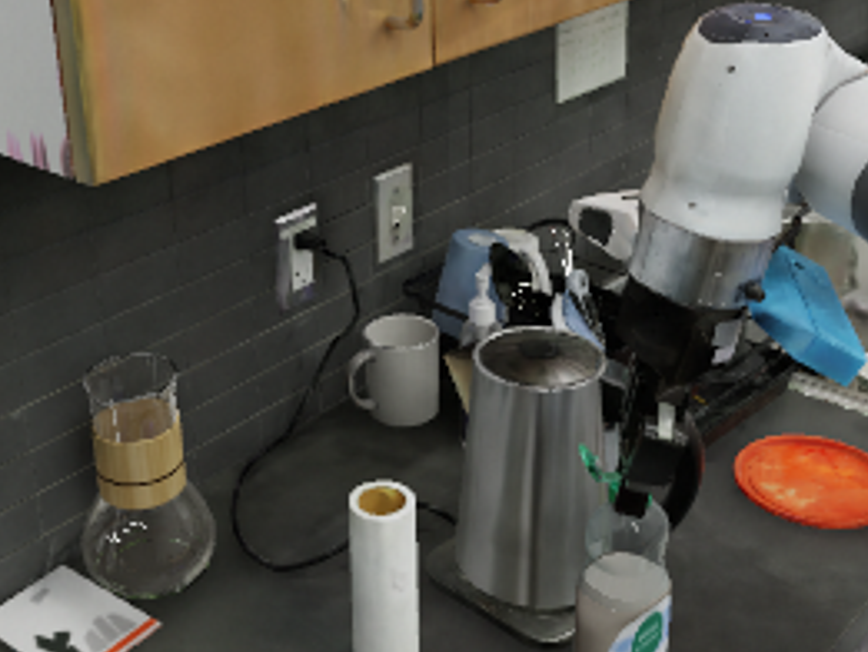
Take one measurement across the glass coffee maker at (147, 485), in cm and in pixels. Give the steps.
True span ~ 22.6 cm
Edge pixels: (147, 352), (147, 595)
Apparent span = 595 - 352 = 243 px
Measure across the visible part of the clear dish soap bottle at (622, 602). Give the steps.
True span ~ 6.7 cm
Edge pixels: (575, 601), (667, 604)
Apparent span = sqrt((667 - 575)**2 + (604 - 601)**2) = 92 px
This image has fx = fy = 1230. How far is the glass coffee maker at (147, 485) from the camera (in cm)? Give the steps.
Depth = focal length * true span / apparent span = 1230 * 22.6 / 243 = 114.4 cm
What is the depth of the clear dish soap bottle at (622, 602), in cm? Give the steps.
Depth = focal length * true span / apparent span = 1230 * 6.7 / 92 = 89.6 cm
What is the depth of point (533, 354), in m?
1.086
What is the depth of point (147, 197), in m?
1.209
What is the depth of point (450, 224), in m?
1.585
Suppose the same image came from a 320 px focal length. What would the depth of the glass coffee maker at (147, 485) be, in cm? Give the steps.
Depth = focal length * true span / apparent span = 320 * 22.6 / 243 = 29.8 cm
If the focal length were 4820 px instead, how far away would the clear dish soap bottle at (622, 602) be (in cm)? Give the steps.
Depth = focal length * true span / apparent span = 4820 * 6.7 / 92 = 351.0 cm
